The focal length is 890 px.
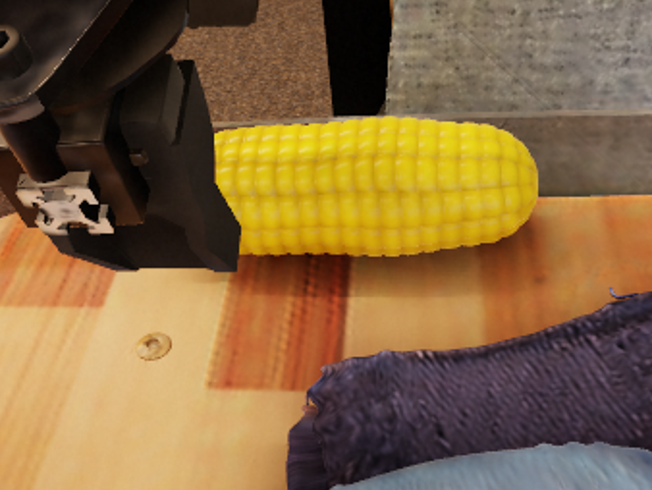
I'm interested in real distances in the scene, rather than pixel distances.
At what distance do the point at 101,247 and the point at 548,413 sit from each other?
0.286 ft

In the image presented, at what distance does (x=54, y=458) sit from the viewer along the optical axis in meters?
0.180

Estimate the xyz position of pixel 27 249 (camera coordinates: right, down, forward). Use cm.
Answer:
(-7.9, 0.1, 23.3)

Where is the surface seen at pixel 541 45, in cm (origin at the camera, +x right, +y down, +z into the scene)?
(5.8, -5.4, 24.3)

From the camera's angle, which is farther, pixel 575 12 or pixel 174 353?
pixel 575 12

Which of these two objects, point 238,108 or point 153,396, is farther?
point 238,108

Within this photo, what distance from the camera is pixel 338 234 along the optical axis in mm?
205

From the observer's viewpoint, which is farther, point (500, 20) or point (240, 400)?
point (500, 20)

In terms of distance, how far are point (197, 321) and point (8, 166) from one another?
0.104m

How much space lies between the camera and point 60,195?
0.110 m

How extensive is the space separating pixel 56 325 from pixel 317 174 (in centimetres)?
7.2

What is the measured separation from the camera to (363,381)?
0.589 ft

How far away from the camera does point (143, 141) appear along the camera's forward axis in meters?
0.111

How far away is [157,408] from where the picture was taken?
0.188 metres

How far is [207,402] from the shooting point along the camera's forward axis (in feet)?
0.619

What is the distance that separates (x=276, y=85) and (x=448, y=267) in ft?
3.761

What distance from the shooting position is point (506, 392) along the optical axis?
0.176 metres
